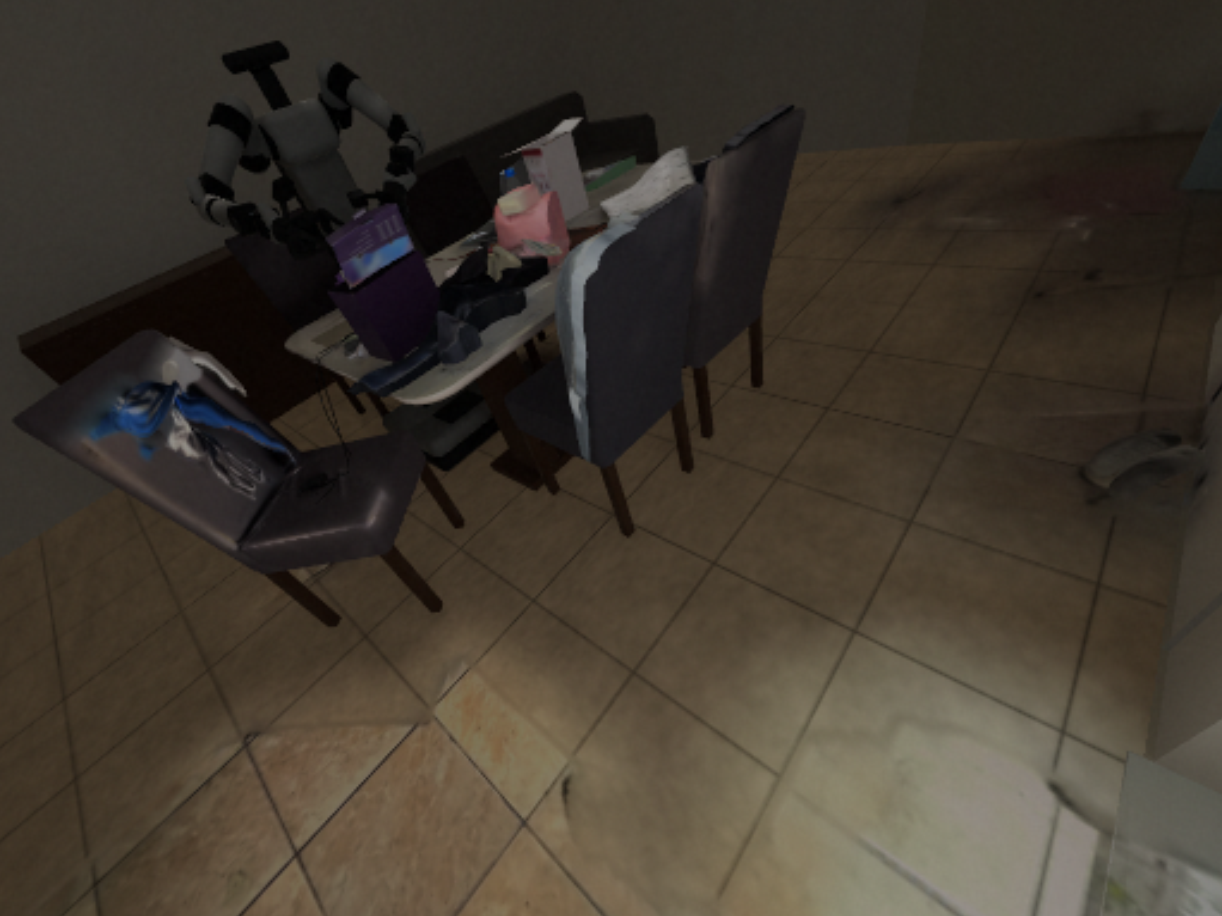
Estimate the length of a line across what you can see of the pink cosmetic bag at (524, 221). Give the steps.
Real span ≈ 21.4 cm
Edges: (495, 228), (561, 214)
Span in the image = √((561 - 495)² + (228 - 214)²) = 67 px
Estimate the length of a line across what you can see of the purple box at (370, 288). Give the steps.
Real span ≈ 24.0 cm
Edges: (337, 306), (425, 261)
Span in the image = √((425 - 337)² + (306 - 261)²) = 99 px
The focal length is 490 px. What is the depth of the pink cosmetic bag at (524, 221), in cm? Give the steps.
Depth = focal length × real span / span in the image = 490 × 21.4 / 67 = 156.5 cm
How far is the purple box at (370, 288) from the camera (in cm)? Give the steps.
Depth = focal length × real span / span in the image = 490 × 24.0 / 99 = 118.8 cm
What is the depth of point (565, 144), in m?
1.663
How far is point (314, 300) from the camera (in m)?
2.452
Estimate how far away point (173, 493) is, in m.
1.281
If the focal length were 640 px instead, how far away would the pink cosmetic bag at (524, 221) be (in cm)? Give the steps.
Depth = focal length × real span / span in the image = 640 × 21.4 / 67 = 204.4 cm
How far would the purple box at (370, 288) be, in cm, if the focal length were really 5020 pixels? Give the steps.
Depth = focal length × real span / span in the image = 5020 × 24.0 / 99 = 1217.0 cm
